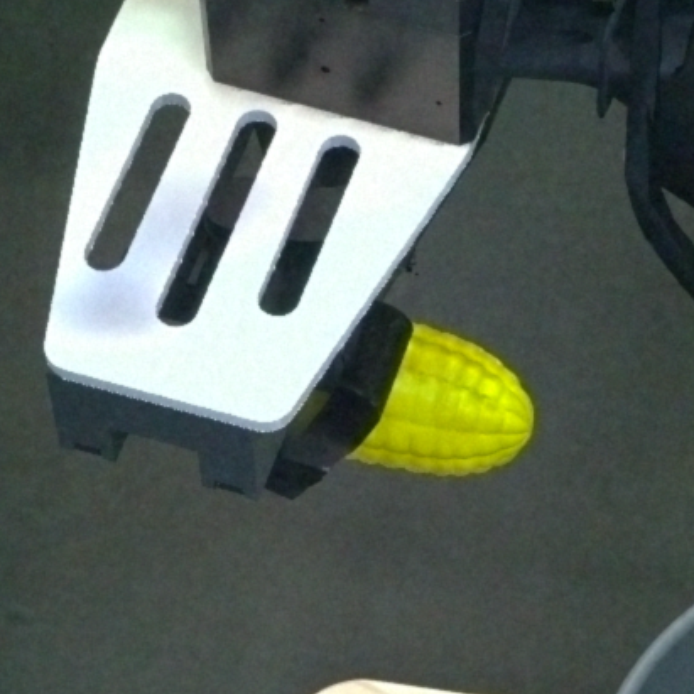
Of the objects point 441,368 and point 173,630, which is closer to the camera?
point 441,368

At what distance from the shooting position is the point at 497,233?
2.876 ft

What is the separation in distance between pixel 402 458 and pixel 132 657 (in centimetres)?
19.5

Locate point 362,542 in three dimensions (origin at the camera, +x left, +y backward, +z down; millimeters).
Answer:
(-4, -826, 48)

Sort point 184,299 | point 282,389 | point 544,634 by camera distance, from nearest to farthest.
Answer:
1. point 282,389
2. point 184,299
3. point 544,634

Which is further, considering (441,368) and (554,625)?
(554,625)

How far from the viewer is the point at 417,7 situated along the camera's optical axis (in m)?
0.520

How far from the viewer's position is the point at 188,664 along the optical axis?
810 mm

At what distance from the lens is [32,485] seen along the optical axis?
843 mm

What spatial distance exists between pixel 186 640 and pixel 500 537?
81 millimetres

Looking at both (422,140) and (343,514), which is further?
(343,514)

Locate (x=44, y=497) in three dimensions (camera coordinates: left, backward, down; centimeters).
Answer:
(7.6, -84.1, 3.8)

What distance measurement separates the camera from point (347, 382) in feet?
1.868

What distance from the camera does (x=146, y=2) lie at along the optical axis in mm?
567

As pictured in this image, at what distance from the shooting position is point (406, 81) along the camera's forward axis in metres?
0.537

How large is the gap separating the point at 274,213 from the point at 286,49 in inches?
1.05

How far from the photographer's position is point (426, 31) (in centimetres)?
52.4

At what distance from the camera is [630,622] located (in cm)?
80.7

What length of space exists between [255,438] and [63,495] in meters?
0.320

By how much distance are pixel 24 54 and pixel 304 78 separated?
38.9cm

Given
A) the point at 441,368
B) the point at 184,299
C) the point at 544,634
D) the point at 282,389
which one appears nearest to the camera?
the point at 282,389

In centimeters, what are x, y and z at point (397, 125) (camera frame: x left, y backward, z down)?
(-0.8, -54.7, -3.6)

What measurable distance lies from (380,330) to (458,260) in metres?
0.298
